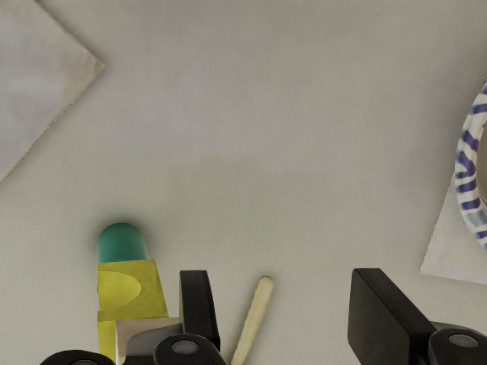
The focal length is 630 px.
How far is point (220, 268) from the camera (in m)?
0.39
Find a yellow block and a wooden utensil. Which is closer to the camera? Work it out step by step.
Yellow block: pixel (130, 284), depth ≈ 30.0 cm
Wooden utensil: pixel (248, 325), depth ≈ 39.9 cm
Comparison: 30.0 < 39.9
Answer: yellow block
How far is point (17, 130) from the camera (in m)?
0.35
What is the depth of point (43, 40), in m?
0.34
